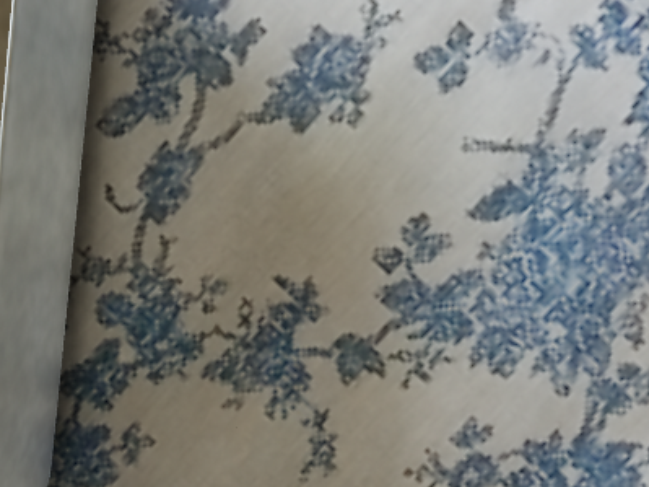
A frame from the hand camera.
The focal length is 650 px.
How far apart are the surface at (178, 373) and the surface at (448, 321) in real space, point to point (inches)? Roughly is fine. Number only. 4
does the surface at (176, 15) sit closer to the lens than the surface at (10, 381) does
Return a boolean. false
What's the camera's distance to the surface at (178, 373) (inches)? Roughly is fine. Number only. 8
